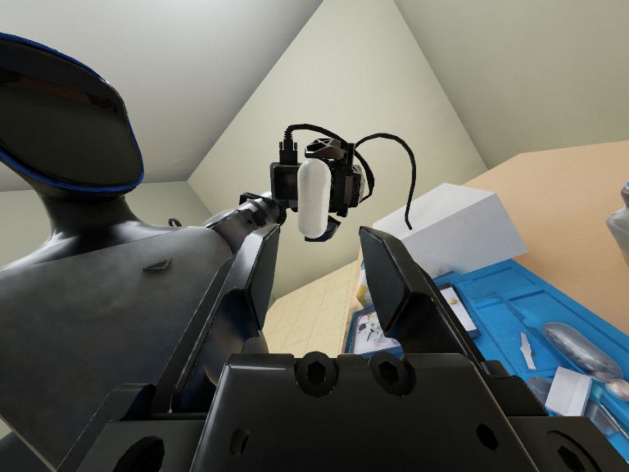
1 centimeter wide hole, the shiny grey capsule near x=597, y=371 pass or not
no
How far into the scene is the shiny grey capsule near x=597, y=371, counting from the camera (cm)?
14.1 centimeters
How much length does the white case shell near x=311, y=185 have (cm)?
5.7 centimeters
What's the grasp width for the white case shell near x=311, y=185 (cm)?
2.2 centimeters
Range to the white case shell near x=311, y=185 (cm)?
12.4 centimeters
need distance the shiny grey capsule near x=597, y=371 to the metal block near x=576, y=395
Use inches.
1.0 inches
